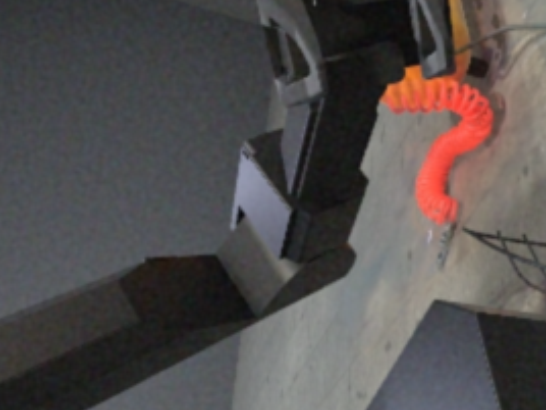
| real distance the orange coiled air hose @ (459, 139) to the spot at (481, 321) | 631 mm |
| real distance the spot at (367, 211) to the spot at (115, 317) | 1180 mm |
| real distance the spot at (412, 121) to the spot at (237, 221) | 897 mm |
